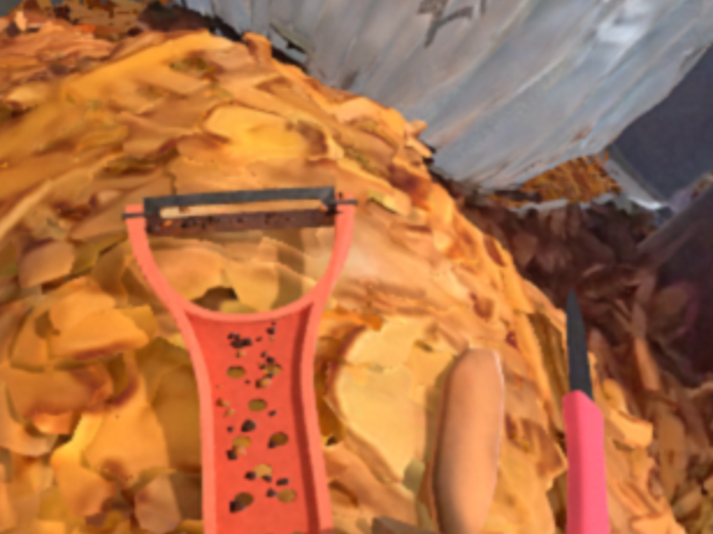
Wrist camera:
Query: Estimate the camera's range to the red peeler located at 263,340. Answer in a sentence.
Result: The photo places the red peeler located at 263,340 at a depth of 143mm.
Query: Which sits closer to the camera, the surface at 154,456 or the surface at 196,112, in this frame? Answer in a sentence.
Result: Comparing how far the surface at 154,456 and the surface at 196,112 are from the camera, the nearer is the surface at 154,456.
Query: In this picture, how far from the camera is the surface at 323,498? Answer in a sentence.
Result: Along the camera's viewing axis, the surface at 323,498 is 130mm out.
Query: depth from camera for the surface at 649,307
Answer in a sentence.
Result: The distance between the lens and the surface at 649,307 is 527mm.
